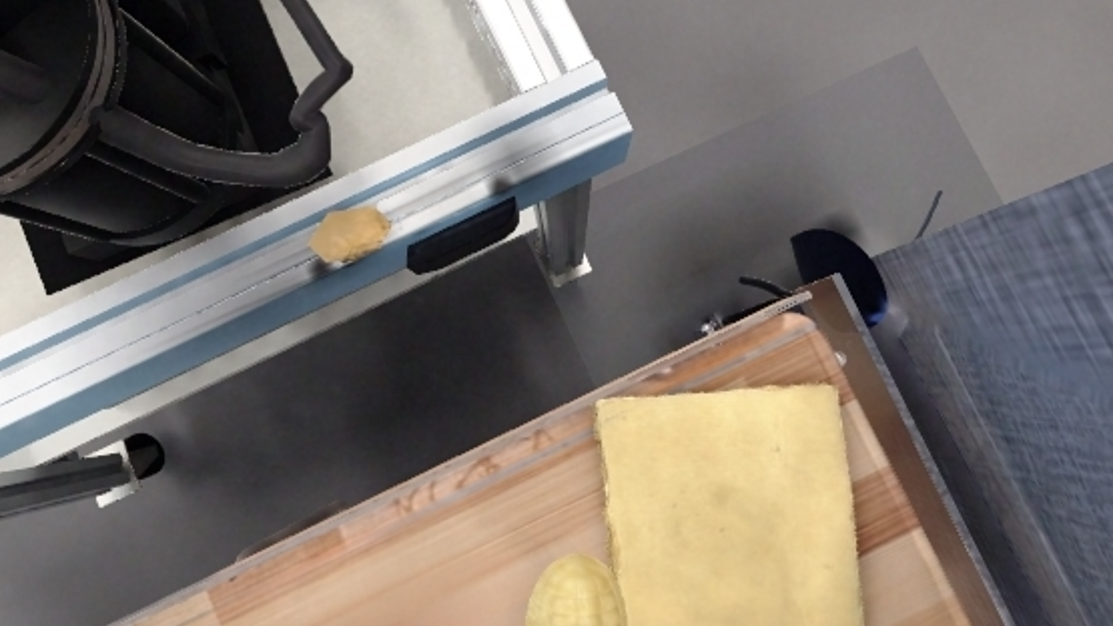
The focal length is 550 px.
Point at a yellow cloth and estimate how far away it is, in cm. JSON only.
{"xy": [724, 564], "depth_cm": 23.8}
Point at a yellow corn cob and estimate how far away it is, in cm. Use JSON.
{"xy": [594, 606], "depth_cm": 16.3}
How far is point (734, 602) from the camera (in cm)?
23.3
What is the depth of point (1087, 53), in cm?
82.4
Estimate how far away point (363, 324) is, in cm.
78.4
